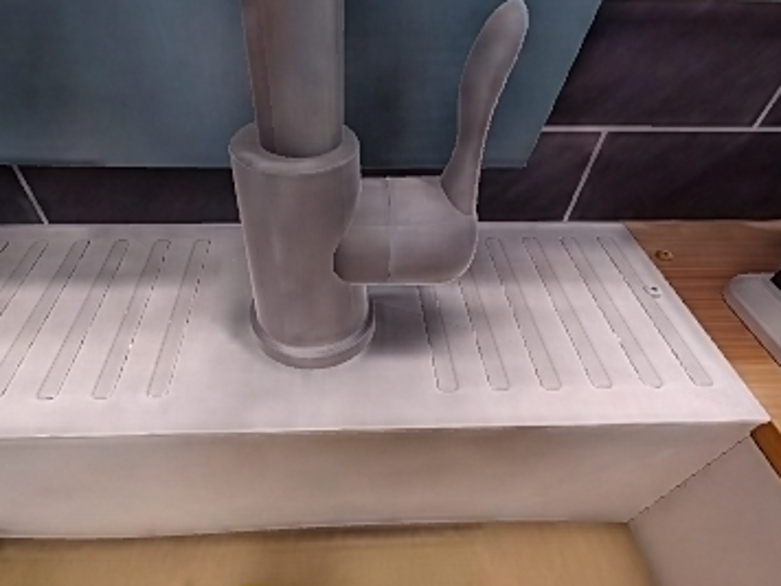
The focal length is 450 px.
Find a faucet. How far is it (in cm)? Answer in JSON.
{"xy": [292, 66], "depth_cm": 10.2}
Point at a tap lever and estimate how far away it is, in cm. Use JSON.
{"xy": [431, 207], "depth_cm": 13.2}
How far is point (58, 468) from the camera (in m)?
0.162
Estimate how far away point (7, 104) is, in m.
0.143
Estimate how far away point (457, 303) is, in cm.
18.7
